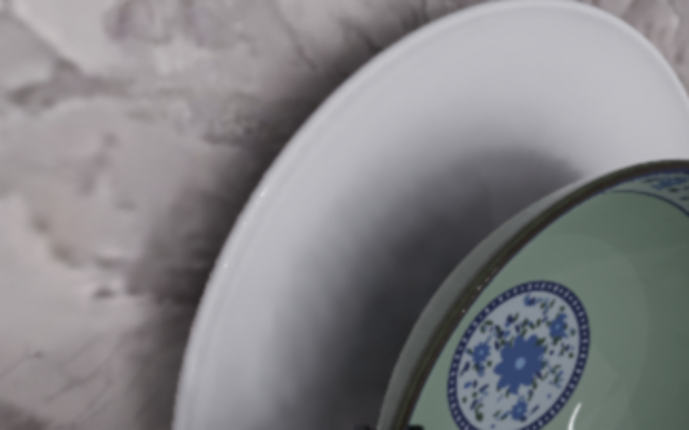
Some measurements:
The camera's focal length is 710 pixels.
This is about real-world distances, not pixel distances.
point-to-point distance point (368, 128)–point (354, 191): 1.9cm
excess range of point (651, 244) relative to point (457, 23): 3.6cm
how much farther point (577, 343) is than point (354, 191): 4.2cm
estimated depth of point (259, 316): 18.2cm
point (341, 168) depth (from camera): 18.5cm
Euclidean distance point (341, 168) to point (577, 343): 11.0cm
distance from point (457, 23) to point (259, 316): 9.0cm
